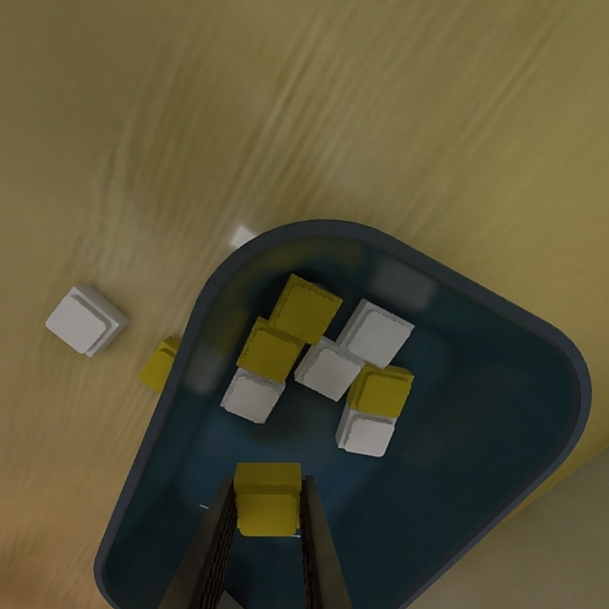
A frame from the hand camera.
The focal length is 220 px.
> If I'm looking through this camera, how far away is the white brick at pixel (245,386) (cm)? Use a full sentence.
From the lens, the white brick at pixel (245,386) is about 12.2cm away.
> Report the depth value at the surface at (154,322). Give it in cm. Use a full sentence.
The surface at (154,322) sits 12.7cm from the camera.
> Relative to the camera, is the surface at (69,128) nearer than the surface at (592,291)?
yes
